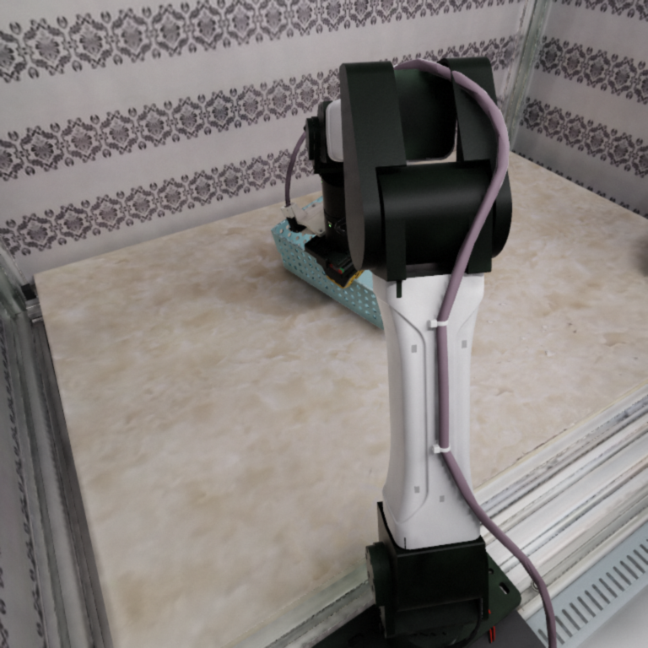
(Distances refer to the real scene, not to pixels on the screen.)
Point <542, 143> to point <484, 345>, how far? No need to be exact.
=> 0.74 m
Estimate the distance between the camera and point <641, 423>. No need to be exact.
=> 0.61 m
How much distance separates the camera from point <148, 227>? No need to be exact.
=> 0.91 m
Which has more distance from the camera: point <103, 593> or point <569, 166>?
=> Point <569, 166>
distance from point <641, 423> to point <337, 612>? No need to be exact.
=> 0.45 m
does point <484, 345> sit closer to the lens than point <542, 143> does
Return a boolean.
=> True
